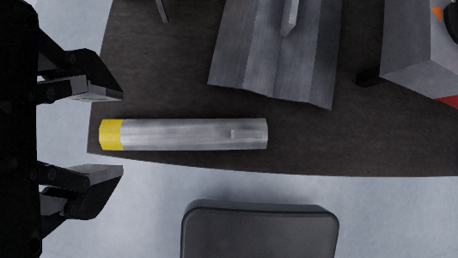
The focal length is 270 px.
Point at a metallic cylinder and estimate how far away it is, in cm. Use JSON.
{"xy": [166, 130], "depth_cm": 19.3}
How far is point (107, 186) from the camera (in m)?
0.131
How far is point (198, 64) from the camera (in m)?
0.223
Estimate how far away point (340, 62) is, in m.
0.244
